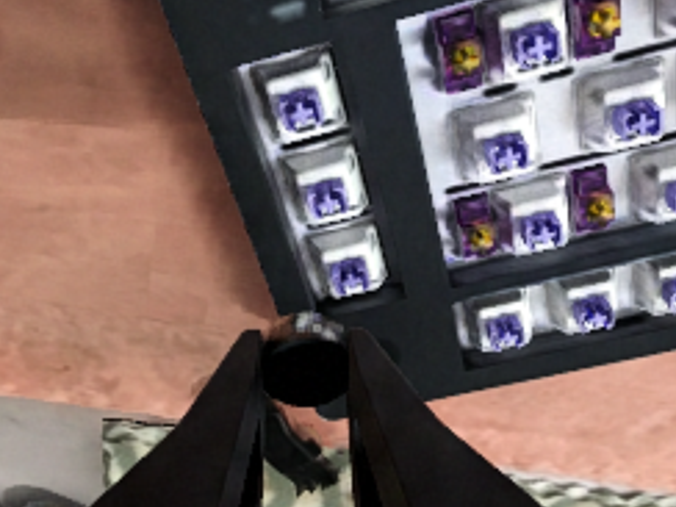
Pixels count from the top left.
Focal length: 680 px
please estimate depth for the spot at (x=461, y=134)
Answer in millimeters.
~132 millimeters

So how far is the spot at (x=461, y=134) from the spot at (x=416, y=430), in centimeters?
~7.1 centimeters

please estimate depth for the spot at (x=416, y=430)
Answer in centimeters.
~7.8 centimeters

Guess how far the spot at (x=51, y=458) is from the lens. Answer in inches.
~8.6 inches

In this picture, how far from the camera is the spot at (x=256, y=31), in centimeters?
~11.4 centimeters

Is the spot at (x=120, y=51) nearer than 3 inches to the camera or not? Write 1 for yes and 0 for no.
0

